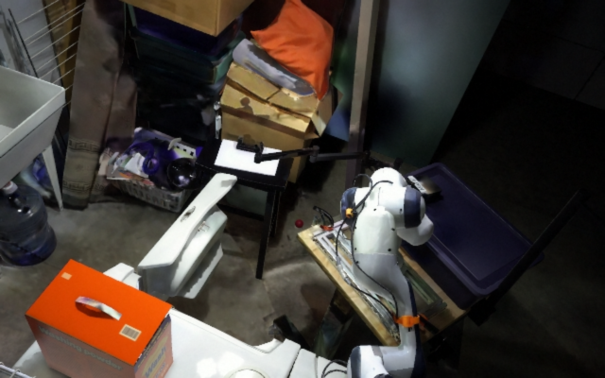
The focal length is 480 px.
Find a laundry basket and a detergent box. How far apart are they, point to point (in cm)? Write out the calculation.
Laundry basket: at (170, 177), depth ≈ 268.4 cm
Detergent box: at (85, 339), depth ≈ 108.7 cm
Difference across the image ≈ 47.6 cm
Depth difference = 268.4 − 108.7 = 159.7 cm
Distance = √(difference across the image² + depth difference²) = √(47.6² + 159.7²) = 166.6 cm
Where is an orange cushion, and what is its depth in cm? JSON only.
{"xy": [302, 52], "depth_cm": 242.4}
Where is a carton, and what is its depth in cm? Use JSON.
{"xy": [288, 98], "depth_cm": 241.1}
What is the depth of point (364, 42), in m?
2.50
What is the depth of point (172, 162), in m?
2.73
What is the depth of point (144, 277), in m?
1.70
